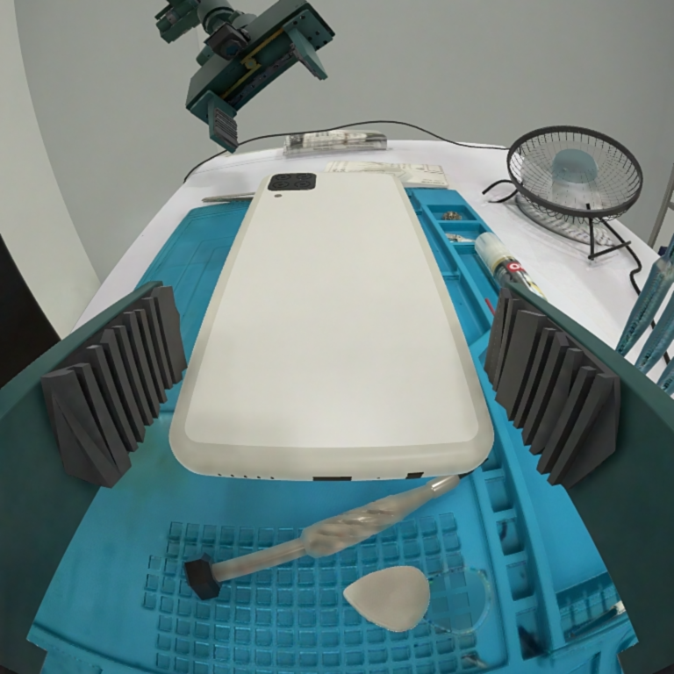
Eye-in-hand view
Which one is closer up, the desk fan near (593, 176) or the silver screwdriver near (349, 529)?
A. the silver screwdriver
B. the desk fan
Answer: A
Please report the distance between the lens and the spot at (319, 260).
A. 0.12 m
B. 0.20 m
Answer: A
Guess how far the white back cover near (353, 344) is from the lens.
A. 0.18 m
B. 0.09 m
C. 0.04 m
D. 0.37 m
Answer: B
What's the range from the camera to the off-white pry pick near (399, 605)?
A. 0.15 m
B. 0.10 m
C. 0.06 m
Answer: B
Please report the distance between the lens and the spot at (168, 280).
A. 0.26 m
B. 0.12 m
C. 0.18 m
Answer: A
